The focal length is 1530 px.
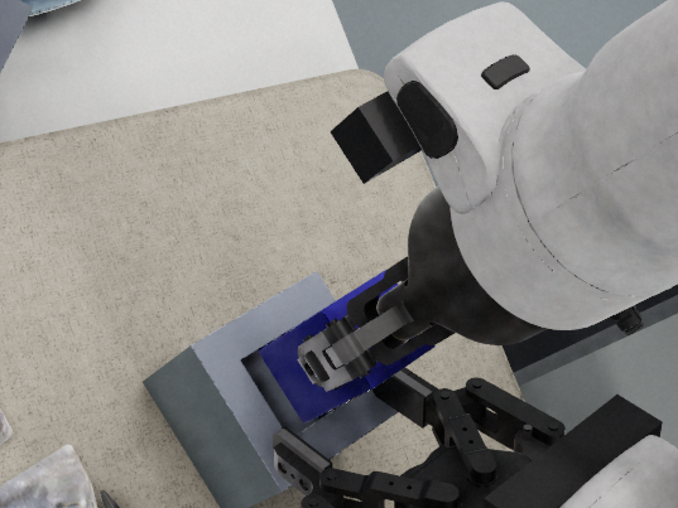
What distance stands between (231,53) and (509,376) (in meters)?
0.28

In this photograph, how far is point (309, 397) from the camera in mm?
765

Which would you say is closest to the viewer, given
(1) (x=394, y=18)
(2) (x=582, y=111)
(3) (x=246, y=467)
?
(2) (x=582, y=111)

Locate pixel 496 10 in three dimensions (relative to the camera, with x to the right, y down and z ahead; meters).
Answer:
(0.063, -0.097, 0.607)

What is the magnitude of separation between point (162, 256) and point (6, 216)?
0.300 feet

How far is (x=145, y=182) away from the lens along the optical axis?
889 millimetres

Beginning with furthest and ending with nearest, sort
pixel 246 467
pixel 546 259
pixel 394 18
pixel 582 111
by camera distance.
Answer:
pixel 394 18 → pixel 246 467 → pixel 546 259 → pixel 582 111

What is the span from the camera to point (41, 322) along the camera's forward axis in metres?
0.83

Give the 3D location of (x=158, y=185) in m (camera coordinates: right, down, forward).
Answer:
(-0.105, -0.040, 0.892)

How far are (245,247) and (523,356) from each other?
0.65m

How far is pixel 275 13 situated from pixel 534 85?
0.47m

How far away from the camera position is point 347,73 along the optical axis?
0.98 m

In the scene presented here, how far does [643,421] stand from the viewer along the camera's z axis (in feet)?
2.23

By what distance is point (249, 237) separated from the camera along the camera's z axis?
0.91 metres

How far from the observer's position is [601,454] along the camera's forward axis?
664 mm

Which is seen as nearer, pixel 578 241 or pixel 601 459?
pixel 578 241

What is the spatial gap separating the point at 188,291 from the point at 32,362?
0.338ft

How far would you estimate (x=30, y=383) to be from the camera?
32.26 inches

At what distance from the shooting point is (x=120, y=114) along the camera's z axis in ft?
3.14

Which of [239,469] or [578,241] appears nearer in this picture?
[578,241]

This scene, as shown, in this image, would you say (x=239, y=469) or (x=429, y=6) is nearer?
(x=239, y=469)

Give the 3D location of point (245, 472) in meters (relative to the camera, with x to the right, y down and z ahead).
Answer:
(-0.049, 0.114, 0.802)

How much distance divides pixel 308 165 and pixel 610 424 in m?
0.33
